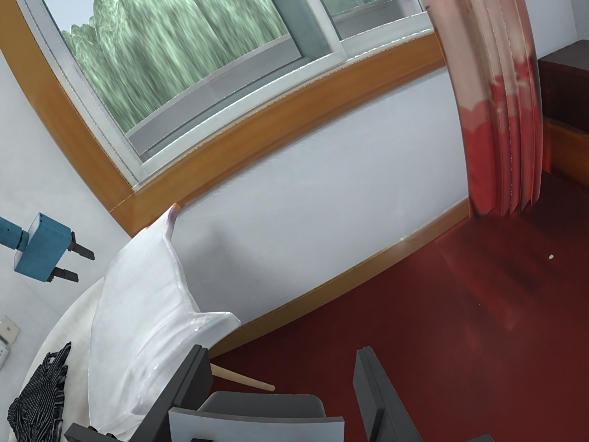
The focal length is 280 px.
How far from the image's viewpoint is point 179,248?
938mm

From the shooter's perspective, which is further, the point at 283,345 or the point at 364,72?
the point at 283,345

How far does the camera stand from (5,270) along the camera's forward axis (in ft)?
2.387

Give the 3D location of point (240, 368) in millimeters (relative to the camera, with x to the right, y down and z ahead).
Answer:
(-247, 677, 1157)

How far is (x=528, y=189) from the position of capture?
0.985 metres

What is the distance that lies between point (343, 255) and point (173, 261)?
31.52 inches

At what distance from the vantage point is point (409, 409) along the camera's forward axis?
0.727 metres

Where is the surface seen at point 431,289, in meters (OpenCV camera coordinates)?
(0.562, 0.279, 1.032)

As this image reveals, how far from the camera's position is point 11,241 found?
0.334 metres

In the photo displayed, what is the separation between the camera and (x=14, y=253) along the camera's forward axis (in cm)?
75.0

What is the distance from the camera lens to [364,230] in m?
1.094

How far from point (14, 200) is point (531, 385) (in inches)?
74.24

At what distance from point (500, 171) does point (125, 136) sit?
143.7 cm

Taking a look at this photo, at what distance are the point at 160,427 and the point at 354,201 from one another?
0.991 m

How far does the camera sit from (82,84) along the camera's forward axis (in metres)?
0.576

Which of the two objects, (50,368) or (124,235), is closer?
(50,368)

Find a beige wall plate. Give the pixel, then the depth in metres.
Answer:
(9, 337), 0.613 metres

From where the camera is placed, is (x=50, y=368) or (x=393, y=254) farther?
(x=393, y=254)

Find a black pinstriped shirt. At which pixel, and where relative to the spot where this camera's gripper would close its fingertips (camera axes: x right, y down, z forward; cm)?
(46,397), offset (-58.6, 34.9, 26.0)
